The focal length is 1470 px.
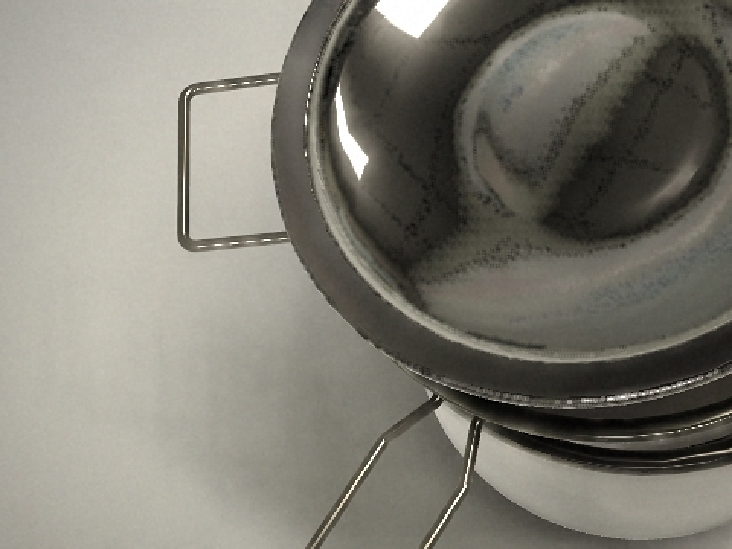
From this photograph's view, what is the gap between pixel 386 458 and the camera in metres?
0.302

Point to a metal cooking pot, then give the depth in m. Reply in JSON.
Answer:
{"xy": [235, 81], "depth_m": 0.239}

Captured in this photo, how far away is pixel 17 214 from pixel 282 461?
0.287 ft

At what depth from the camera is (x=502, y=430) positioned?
23.1 centimetres

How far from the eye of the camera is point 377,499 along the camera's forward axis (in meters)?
0.300

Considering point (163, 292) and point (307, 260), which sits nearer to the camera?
point (307, 260)

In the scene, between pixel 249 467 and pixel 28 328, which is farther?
pixel 28 328

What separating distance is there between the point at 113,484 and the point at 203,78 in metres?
0.097

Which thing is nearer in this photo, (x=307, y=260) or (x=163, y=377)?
(x=307, y=260)

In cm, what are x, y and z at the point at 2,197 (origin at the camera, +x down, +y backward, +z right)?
(-1.8, -34.0, -8.3)

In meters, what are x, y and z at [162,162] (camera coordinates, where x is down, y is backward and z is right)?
(-0.026, -0.337, -0.046)

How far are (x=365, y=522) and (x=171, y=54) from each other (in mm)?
122

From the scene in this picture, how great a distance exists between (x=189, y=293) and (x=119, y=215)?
0.026 metres

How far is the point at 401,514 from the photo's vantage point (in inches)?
11.71

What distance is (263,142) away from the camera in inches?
13.17

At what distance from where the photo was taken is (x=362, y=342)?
1.026 feet

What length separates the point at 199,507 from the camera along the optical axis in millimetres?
305

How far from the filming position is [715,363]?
19.7cm
